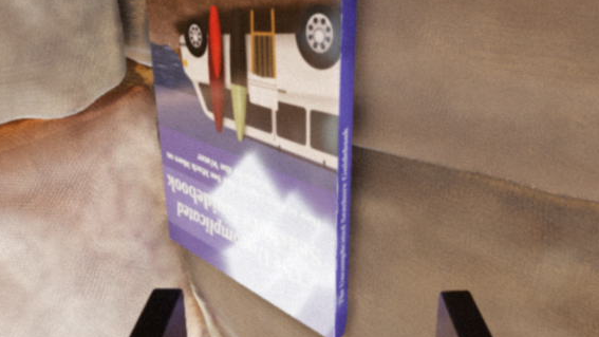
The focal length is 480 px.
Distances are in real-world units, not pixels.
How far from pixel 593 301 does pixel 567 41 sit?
10.0cm

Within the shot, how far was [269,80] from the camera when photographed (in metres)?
0.235

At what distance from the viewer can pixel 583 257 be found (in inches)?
7.24

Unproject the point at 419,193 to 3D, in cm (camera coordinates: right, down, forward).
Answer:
(5.6, 1.1, 22.4)

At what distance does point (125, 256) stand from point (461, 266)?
215 mm

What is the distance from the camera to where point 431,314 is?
0.741 feet

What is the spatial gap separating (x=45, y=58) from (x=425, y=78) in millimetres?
215

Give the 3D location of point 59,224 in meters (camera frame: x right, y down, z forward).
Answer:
(-0.143, 0.032, 0.298)

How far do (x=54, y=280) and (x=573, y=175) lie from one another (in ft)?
0.917

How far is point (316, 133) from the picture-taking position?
0.224m

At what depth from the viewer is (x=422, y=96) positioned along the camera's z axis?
21.2cm

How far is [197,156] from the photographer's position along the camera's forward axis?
30.0cm

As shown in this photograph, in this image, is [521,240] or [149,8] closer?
[521,240]

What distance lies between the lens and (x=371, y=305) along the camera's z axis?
24.7 centimetres

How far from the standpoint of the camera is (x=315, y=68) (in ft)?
0.696

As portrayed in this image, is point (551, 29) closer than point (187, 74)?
Yes

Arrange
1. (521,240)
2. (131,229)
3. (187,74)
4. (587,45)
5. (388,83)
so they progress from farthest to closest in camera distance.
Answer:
(131,229)
(187,74)
(388,83)
(521,240)
(587,45)
